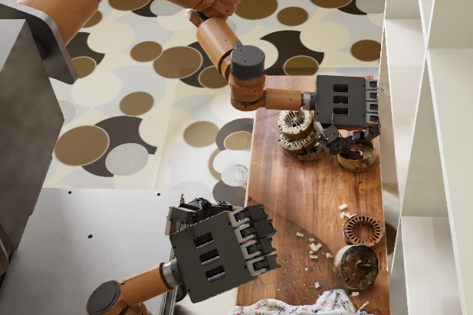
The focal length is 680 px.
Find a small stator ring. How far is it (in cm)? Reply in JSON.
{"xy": [376, 228], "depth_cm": 156.2}
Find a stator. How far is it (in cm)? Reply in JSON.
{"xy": [315, 136], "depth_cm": 170.5}
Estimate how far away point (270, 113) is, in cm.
186.3
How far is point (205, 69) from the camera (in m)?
2.699
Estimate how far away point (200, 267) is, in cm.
115.9
